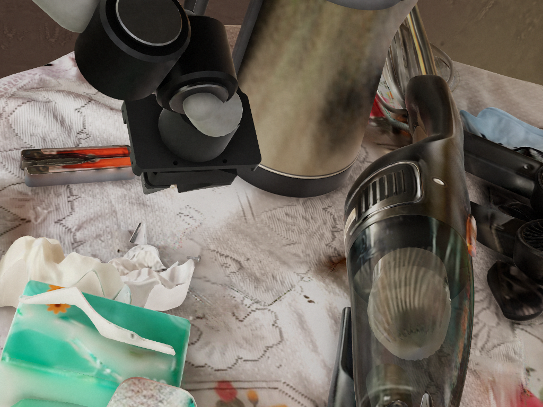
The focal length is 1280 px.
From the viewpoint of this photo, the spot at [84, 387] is ninety-four centimetres away.
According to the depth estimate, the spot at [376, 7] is one hundred ten centimetres from the camera.
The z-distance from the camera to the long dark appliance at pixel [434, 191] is one hundred eleven centimetres.
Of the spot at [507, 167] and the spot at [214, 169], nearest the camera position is the spot at [214, 169].
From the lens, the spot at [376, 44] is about one hundred fourteen centimetres away.
